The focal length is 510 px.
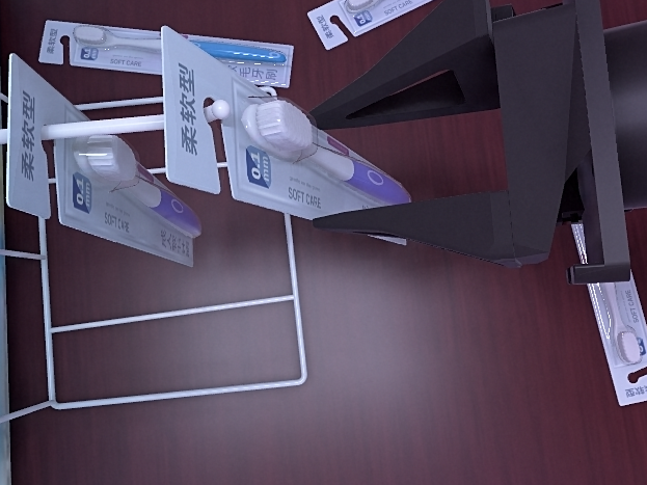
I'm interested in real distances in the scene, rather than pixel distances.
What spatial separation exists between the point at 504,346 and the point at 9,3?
53.4 centimetres

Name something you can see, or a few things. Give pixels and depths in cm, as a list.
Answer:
- white wire rack [166, 396]: 41.3 cm

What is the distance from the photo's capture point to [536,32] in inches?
5.72

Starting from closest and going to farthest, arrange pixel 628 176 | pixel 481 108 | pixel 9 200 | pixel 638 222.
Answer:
pixel 9 200, pixel 628 176, pixel 481 108, pixel 638 222

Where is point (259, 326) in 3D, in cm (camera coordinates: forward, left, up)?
(42.8, 5.4, -7.1)

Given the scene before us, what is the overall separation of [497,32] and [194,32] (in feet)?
1.242

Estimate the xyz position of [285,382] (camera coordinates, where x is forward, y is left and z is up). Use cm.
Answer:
(41.7, 3.2, -11.5)

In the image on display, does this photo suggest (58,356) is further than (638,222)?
No

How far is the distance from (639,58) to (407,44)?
6.7 cm

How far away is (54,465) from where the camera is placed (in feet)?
1.336

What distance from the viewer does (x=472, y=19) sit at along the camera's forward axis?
0.502ft

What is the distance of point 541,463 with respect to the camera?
41.8 centimetres

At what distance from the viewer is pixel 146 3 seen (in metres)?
0.466

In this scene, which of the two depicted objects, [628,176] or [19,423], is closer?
[628,176]

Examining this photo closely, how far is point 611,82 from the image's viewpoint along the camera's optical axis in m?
0.142

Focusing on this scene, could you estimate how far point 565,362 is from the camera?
1.411 feet

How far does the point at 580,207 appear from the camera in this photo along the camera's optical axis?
18.1 cm

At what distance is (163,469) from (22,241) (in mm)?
227
